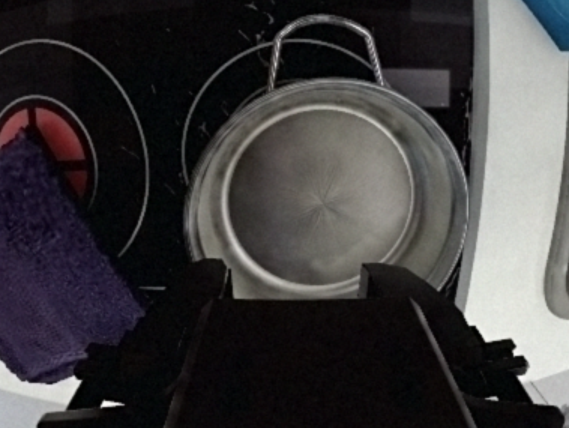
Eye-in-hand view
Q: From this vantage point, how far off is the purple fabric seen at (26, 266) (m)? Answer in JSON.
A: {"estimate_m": 0.150}
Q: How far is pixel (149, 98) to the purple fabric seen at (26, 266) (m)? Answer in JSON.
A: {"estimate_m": 0.094}
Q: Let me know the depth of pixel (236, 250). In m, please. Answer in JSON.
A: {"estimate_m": 0.162}
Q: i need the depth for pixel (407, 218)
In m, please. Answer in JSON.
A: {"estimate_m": 0.160}
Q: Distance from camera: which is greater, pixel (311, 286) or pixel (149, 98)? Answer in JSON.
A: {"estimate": "pixel (311, 286)"}
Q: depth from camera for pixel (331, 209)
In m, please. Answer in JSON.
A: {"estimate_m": 0.158}
